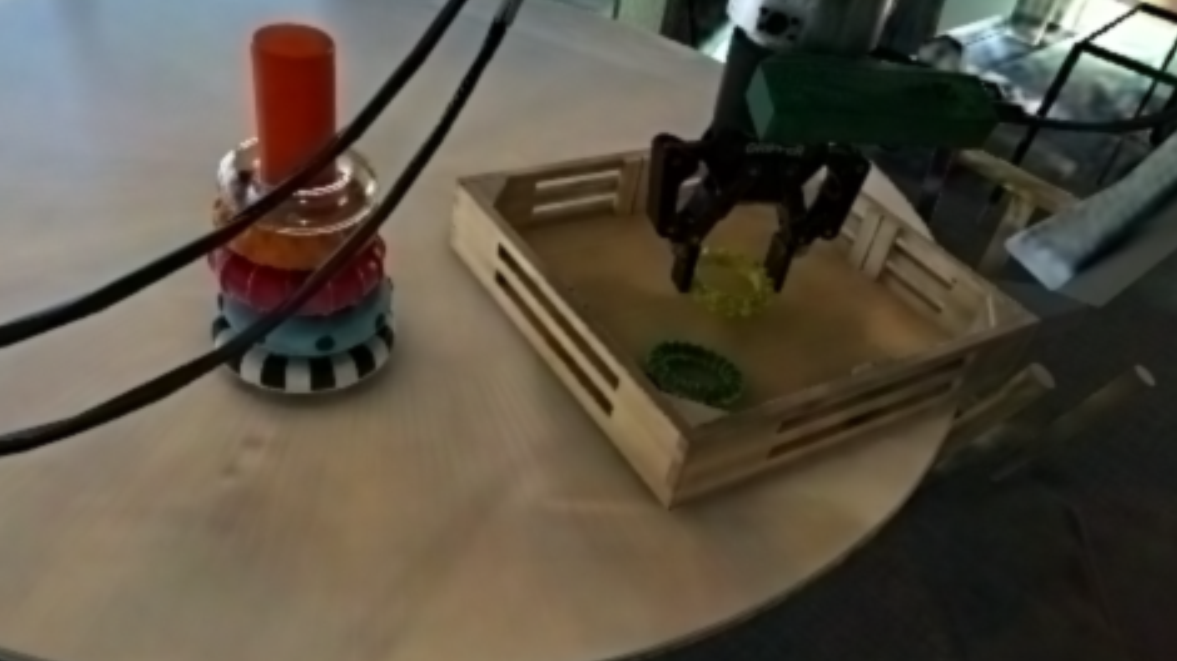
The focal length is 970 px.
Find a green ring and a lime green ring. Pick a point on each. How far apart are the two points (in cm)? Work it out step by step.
Green ring: at (729, 371), depth ≈ 62.0 cm
Lime green ring: at (702, 286), depth ≈ 64.5 cm
Gap across the image ≈ 5.9 cm
Depth gap = 64.5 − 62.0 = 2.5 cm
Total distance = √(gap across the image² + depth gap²) = √(5.9² + 2.5²) = 6.4 cm
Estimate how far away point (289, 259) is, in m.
0.50
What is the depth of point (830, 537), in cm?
54.7
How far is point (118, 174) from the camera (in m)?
0.70
